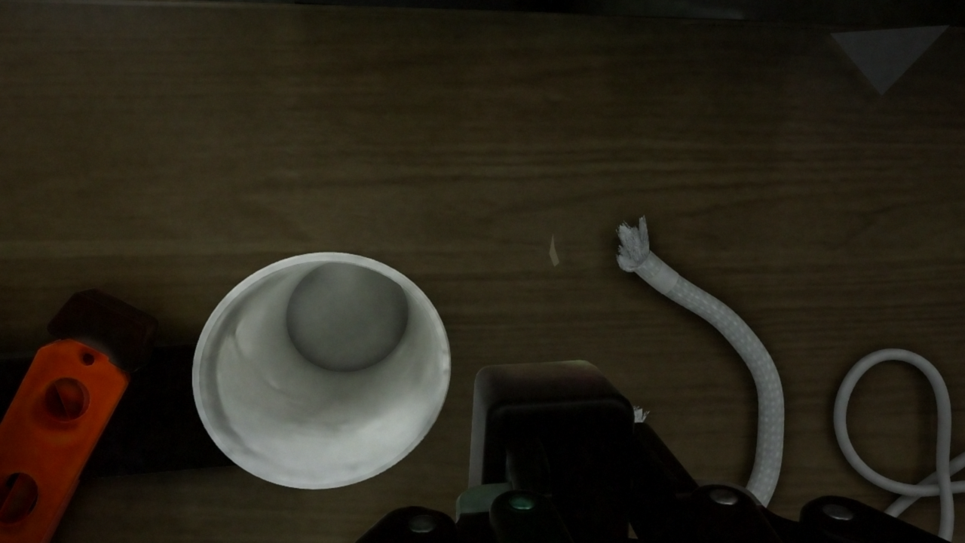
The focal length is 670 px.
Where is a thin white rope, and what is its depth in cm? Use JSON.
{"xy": [929, 486], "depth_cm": 37.2}
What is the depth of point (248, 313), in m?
0.27
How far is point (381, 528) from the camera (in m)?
0.11
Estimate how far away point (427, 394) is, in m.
0.26
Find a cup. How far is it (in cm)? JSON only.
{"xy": [366, 384], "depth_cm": 32.1}
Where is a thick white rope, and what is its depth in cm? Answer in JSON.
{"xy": [760, 477], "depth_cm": 36.2}
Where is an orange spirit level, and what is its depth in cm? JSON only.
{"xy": [53, 437], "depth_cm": 31.4}
